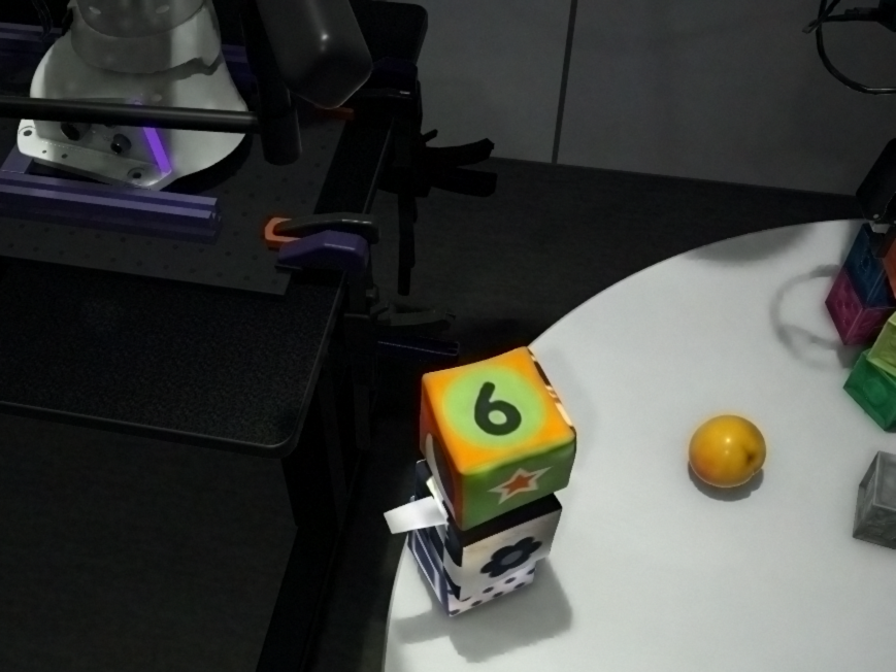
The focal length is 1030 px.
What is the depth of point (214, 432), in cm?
83.9
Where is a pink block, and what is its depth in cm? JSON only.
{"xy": [859, 320], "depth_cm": 93.0}
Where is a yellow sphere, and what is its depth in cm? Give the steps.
Position in the image: (714, 446)
Edges: (700, 477), (753, 424)
Span in the image = sqrt((753 - 700)^2 + (477 - 424)^2) = 75 px
Actual span: about 6.2 cm
Depth = focal length * actual span / span in the image = 1030 * 6.2 / 75 = 85.1 cm
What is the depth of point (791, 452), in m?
0.899
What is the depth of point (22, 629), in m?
1.632
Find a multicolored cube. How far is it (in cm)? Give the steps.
Position in the image: (508, 460)
Edges: (465, 364), (525, 503)
Span in the image = sqrt((525 - 465)^2 + (503 - 364)^2) = 151 px
Actual span: about 10.1 cm
Depth = focal length * actual span / span in the image = 1030 * 10.1 / 151 = 68.9 cm
